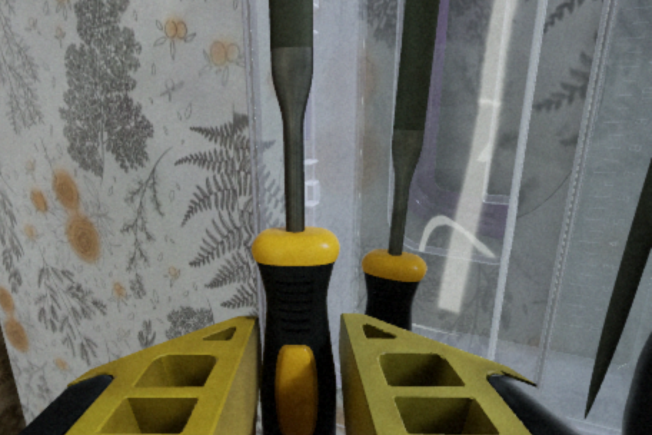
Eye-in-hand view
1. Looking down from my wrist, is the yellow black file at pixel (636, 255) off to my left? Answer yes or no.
No
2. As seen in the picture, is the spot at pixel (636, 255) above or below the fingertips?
Above
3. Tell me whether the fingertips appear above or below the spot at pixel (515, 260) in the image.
Below
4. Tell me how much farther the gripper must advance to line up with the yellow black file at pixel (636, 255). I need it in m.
0.008
